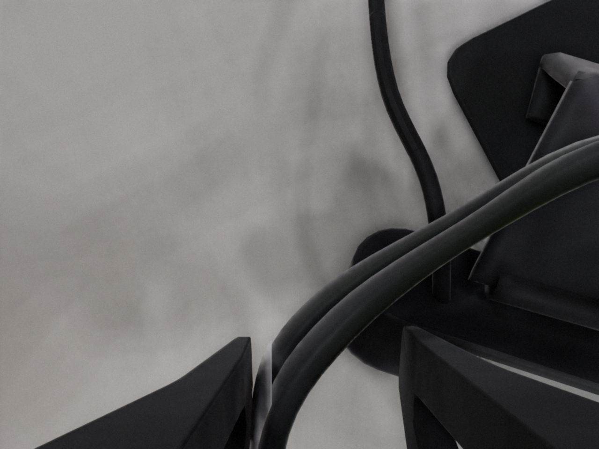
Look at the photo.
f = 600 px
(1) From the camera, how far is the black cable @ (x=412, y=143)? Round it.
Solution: 13 centimetres
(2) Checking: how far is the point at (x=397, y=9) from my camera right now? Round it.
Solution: 17 centimetres
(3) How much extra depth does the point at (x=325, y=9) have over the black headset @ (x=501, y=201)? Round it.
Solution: 6 centimetres
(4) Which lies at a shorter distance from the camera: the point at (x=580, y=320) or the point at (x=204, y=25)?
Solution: the point at (x=580, y=320)
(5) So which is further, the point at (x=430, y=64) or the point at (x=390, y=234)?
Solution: the point at (x=430, y=64)
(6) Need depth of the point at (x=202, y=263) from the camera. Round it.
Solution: 15 centimetres
